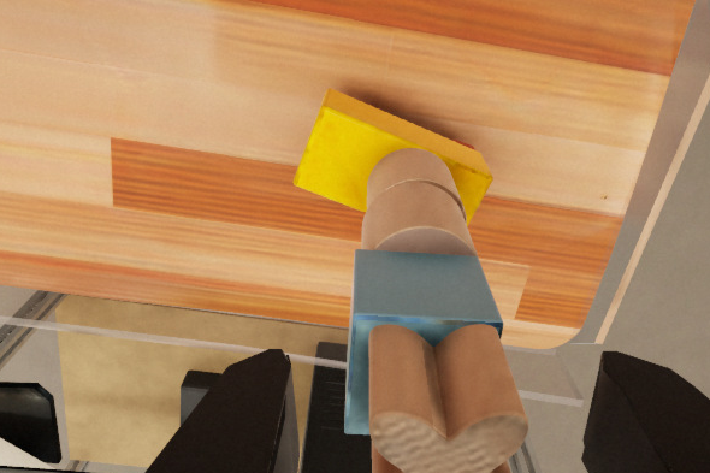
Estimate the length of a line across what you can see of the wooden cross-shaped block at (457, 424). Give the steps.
Real size ≈ 2.4 cm
Opposite edges: (369, 424), (528, 424)
Apparent size = 528 - 369 = 159 px
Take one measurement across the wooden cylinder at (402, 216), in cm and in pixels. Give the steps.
Real size ≈ 2.7 cm
Opposite edges: (365, 214), (464, 220)
Apparent size = √((464 - 365)² + (220 - 214)²) = 99 px
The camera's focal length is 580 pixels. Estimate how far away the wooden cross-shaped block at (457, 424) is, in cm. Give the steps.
Depth = focal length · real size / apparent size = 580 · 2.4 / 159 = 8.8 cm
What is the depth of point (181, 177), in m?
0.25
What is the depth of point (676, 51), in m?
0.23
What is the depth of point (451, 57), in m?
0.23
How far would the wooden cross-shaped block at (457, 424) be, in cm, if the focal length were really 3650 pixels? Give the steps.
Depth = focal length · real size / apparent size = 3650 · 2.4 / 159 = 55.1 cm
